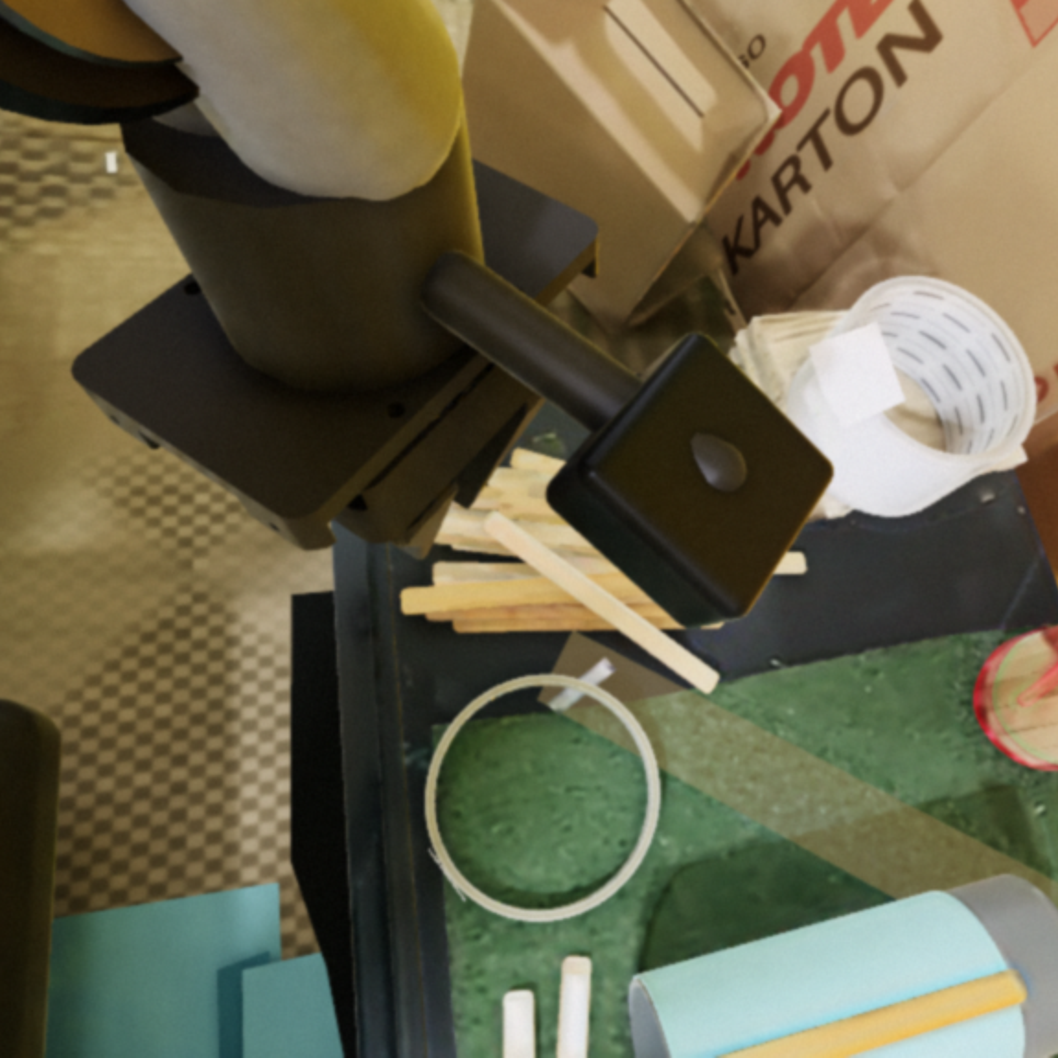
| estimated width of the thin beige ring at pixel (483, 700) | 3.8 inches |
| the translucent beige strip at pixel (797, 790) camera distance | 14.3 inches |
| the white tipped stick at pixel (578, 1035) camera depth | 12.1 inches |
